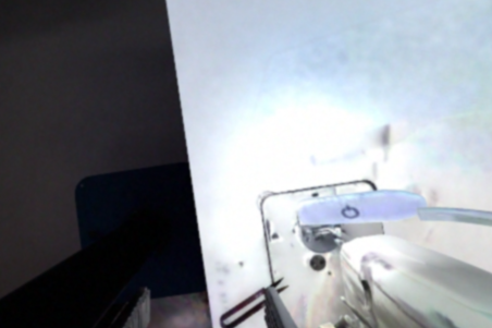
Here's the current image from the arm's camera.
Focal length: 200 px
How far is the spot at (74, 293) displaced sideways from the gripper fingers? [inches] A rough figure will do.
Left 10 inches.

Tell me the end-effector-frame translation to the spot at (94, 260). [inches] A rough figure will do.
Left 10 inches; down 5 inches; forward 11 inches.

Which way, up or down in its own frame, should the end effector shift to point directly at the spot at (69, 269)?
Down.

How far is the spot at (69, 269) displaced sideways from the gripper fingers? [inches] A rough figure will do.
Left 11 inches.

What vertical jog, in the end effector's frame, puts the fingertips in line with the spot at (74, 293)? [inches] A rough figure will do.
Down 5 inches.

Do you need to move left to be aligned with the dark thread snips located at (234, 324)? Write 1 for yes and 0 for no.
0

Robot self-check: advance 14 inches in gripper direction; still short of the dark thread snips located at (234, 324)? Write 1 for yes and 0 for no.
0

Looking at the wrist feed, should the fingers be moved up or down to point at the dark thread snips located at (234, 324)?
Down.

